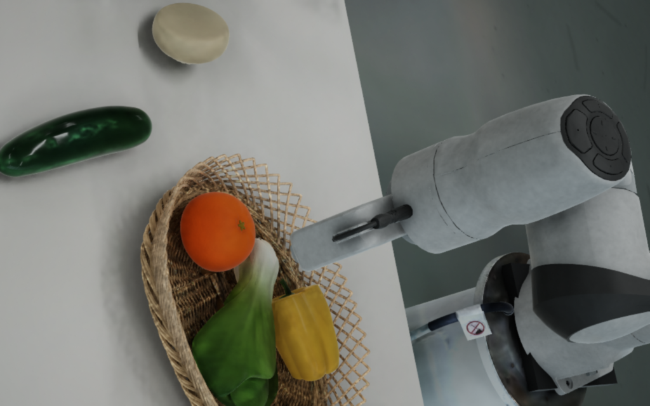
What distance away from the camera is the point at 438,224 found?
859 millimetres

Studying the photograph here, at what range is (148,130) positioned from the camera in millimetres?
1022

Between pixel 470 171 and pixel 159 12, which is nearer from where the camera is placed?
pixel 470 171

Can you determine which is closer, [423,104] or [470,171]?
[470,171]

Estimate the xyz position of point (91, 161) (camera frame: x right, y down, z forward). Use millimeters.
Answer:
(-220, -39, 1003)

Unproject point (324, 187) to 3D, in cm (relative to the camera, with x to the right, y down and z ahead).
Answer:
(0.0, -1.8, 122.7)

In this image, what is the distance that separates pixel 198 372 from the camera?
0.934m

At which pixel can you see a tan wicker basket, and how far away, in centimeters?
[164,281], 94.3 centimeters

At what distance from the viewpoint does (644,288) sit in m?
0.833

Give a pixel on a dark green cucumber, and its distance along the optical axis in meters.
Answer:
[23, 156], 0.914 meters

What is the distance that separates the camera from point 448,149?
33.75 inches

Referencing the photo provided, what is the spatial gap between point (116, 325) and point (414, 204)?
0.990ft

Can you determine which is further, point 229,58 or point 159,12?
point 229,58

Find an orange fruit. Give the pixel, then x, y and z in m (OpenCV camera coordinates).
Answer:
(219, 215), at (-0.098, 0.012, 0.993)

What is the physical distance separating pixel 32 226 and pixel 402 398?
484mm

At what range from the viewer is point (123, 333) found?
38.13 inches

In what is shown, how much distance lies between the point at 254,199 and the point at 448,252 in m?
1.588

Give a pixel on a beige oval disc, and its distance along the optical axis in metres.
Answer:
(205,42), 1.074 metres

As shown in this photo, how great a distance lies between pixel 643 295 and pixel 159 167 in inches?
19.08

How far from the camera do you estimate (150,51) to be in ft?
3.606

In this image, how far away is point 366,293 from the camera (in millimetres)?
1222

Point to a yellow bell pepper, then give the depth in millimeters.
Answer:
[306, 321], 1052 millimeters
